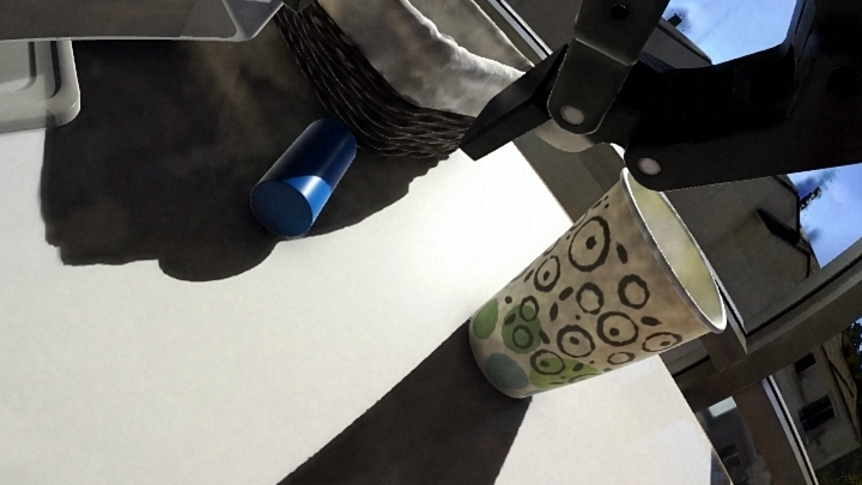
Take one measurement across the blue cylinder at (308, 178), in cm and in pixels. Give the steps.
True size ≈ 2.8 cm
Edge pixels: (279, 158), (331, 193)
Size in pixels = sqrt((331 - 279)^2 + (193 - 158)^2) = 63 px
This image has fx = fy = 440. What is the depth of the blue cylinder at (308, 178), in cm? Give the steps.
Depth = focal length * true size / size in pixels = 440 * 2.8 / 63 = 19.6 cm
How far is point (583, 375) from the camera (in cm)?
19.1
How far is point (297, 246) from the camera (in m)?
0.194
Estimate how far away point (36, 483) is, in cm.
7.4
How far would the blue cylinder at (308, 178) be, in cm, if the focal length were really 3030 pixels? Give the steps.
Depth = focal length * true size / size in pixels = 3030 * 2.8 / 63 = 134.7 cm
